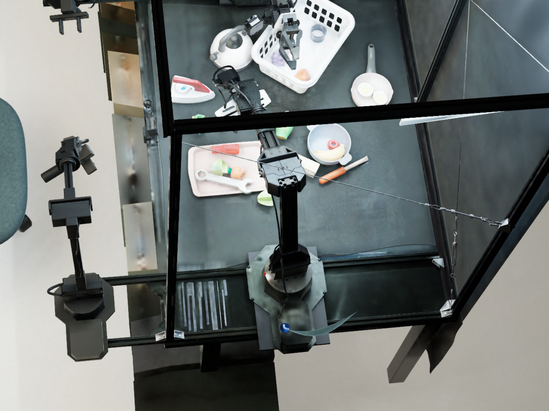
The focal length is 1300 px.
Could you estimate how far the grey wrench located at (x=240, y=183) is from the camera?

That's 3.52 m.

What is the Euclidean distance between the grey wrench located at (x=240, y=183) and the spot at pixel (x=348, y=63)?

Best guess: 0.50 m.

How far off is the spot at pixel (x=348, y=63) from whoever took this picture?

Maybe 3.71 m.

please estimate depth for the spot at pixel (x=499, y=101)

About 2.24 m from the camera.

Has the spot at pixel (x=208, y=99) got more than 2 m of space between it and the camera?

yep

Not the pixel distance, the real one: how far is the spot at pixel (x=311, y=210) from the spot at pixel (x=210, y=30)?

roughly 0.62 m

Report the depth value at the spot at pixel (x=425, y=239).

Depth: 3.52 m.

Can you measure the spot at pixel (x=208, y=99) to the spot at pixel (x=339, y=148)?

Looks like 0.39 m.

